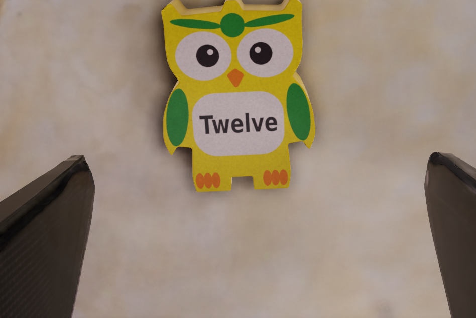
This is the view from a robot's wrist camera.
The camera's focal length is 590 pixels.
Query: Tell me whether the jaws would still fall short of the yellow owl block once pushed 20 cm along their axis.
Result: No.
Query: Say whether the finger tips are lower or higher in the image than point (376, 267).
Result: Higher.
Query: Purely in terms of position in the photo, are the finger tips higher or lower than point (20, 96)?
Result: Lower.
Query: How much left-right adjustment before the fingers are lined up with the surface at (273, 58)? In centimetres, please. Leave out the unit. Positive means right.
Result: 0.6
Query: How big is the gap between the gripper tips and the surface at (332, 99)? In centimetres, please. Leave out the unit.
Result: 9.3
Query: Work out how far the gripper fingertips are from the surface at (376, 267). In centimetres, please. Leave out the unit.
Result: 13.2
